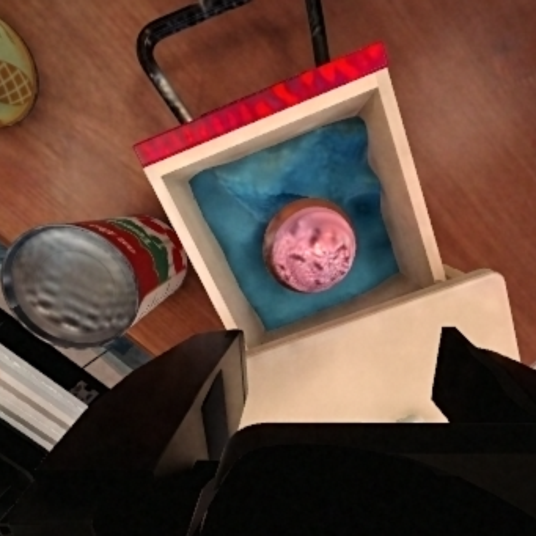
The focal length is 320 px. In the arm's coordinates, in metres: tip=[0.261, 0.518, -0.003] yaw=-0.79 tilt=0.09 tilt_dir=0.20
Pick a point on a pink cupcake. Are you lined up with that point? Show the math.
Pink cupcake: at (299, 258)
Spot straight below the gripper: (316, 286)
Error right in the image: about -0.009 m
Error up in the image: about 0.016 m
Image right, in the arm's axes = (cos(yaw), sin(yaw)) = (cos(-0.79), sin(-0.79)) = (0.704, -0.710)
Image up, in the arm's axes = (-sin(yaw), cos(yaw)) = (0.710, 0.704)
Move = error right * image right + error up * image up = -0.009 * (0.704, -0.710) + 0.016 * (0.710, 0.704) = (0.005, 0.018) m
Target = tip + move = (0.261, 0.518) + (0.005, 0.018) = (0.266, 0.536) m
Distance to move = sqrt(0.005^2 + 0.018^2) = 0.019 m
Lined up (within 0.02 m)? 0.019 < 0.02, so yes
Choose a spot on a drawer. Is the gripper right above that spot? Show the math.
Drawer: at (205, 137)
Spot straight below the gripper: (316, 286)
Error right in the image: about -0.048 m
Error up in the image: about 0.068 m
Image right, in the arm's axes = (cos(yaw), sin(yaw)) = (cos(-0.79), sin(-0.79)) = (0.704, -0.710)
Image up, in the arm's axes = (-sin(yaw), cos(yaw)) = (0.710, 0.704)
Move = error right * image right + error up * image up = -0.048 * (0.704, -0.710) + 0.068 * (0.710, 0.704) = (0.014, 0.082) m
Target = tip + move = (0.261, 0.518) + (0.014, 0.082) = (0.275, 0.600) m
Distance to move = sqrt(0.014^2 + 0.082^2) = 0.083 m
Lined up (within 0.02 m)? 0.083 >= 0.02, so no
